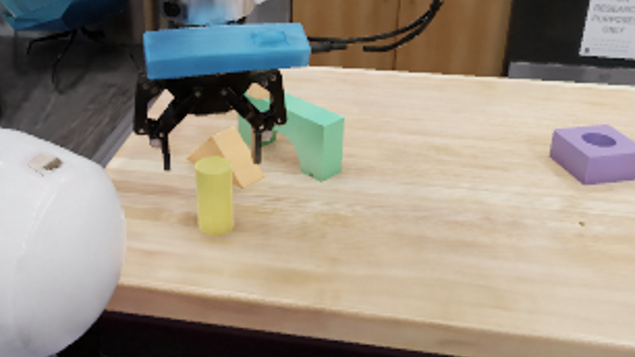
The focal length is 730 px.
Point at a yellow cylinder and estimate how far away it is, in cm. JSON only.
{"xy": [210, 223], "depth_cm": 77.0}
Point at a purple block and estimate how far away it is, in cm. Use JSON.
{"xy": [584, 154], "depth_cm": 85.4}
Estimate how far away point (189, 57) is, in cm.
59.8
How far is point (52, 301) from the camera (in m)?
0.318
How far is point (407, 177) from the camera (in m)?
0.883
